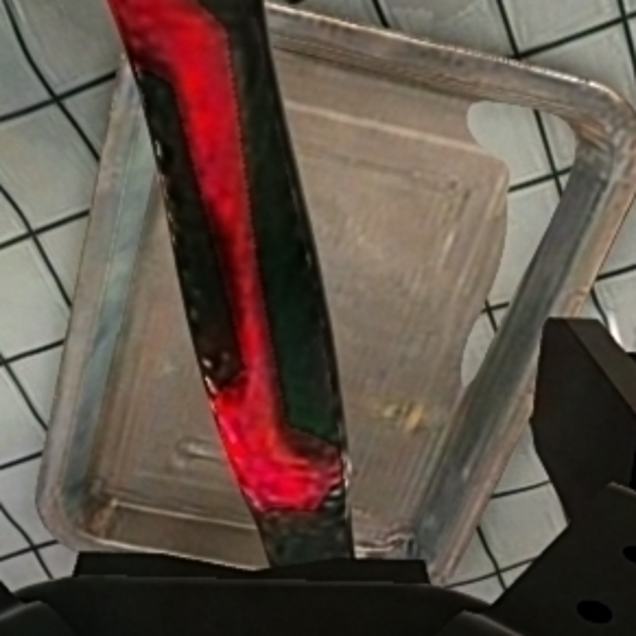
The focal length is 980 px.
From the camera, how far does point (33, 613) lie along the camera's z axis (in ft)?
0.224

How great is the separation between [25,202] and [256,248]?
0.186m

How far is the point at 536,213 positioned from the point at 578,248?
0.020 meters

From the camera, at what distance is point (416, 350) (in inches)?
15.48

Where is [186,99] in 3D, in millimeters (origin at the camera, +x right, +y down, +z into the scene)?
(-25, -41, 180)

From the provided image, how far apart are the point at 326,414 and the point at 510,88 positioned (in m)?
0.153

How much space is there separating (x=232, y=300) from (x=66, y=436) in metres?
0.213

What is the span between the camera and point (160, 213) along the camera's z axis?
13.91 inches

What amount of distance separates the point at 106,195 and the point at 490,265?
5.72 inches

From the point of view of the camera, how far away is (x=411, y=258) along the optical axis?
1.214 ft

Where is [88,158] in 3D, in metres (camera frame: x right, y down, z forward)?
(-0.081, -0.057, 0.341)

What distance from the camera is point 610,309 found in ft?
1.271

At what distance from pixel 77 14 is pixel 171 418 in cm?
17.1

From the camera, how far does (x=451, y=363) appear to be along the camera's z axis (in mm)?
398

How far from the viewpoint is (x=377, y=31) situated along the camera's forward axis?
0.303m

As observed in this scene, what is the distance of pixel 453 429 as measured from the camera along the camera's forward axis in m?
0.416

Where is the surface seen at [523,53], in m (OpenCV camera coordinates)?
(0.069, -0.089, 0.327)

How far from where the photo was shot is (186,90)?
0.179m
